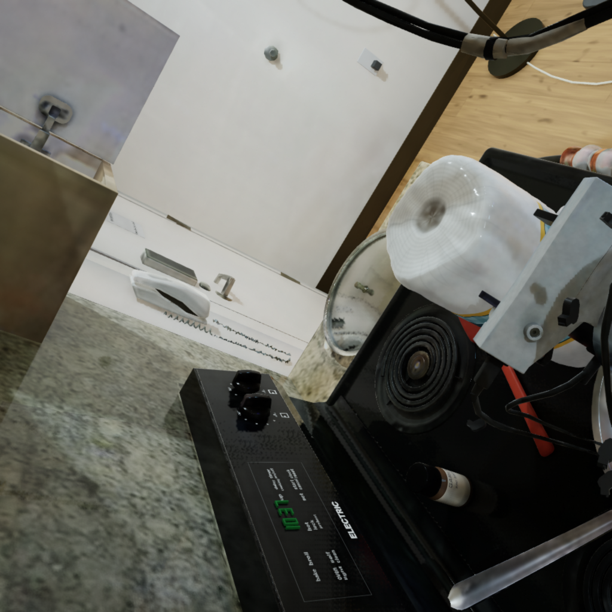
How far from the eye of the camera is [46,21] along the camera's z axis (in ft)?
3.013

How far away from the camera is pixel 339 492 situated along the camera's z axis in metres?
0.777

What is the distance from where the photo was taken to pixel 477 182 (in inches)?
22.75

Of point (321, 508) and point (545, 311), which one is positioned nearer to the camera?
point (545, 311)

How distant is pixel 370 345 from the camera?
107.2cm

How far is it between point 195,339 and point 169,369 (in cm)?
27.7

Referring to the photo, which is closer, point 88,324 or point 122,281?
point 88,324

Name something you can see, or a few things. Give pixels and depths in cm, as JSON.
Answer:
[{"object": "stove coil", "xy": [419, 371], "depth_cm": 93.3}, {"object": "frying pan", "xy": [462, 591], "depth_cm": 60.5}, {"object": "spice jar", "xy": [450, 486], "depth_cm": 75.2}, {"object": "range knob", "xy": [247, 381], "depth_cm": 94.4}]

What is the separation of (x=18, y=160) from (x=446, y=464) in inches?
29.04

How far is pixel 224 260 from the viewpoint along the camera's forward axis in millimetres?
2303

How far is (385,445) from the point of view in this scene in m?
0.945

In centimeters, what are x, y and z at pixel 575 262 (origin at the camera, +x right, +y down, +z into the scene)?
(17.7, -2.9, 37.3)

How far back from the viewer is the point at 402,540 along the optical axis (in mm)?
797

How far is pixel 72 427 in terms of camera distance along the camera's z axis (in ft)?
2.434

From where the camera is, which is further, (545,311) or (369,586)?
(369,586)

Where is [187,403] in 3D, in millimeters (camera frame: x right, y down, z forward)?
(-196, 161, 941)

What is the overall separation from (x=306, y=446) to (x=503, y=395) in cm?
29.1

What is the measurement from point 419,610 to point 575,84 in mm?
2122
